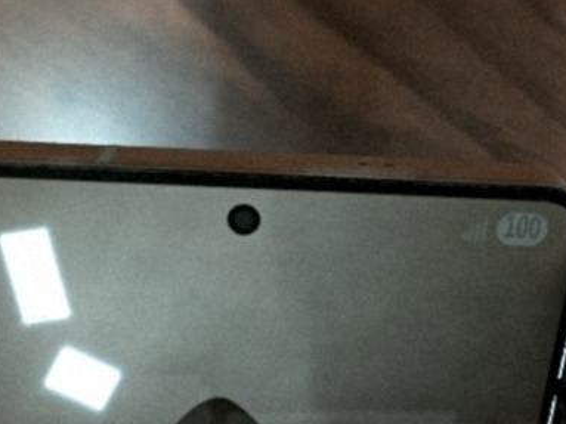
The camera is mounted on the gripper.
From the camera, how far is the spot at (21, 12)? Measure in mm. 174 millimetres
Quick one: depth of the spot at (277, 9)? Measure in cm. 17.3 centimetres
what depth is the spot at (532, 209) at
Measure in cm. 8.4 centimetres
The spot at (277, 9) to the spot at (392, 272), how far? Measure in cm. 10.3 centimetres
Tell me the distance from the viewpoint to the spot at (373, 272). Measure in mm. 86 millimetres
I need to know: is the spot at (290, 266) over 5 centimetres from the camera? Yes
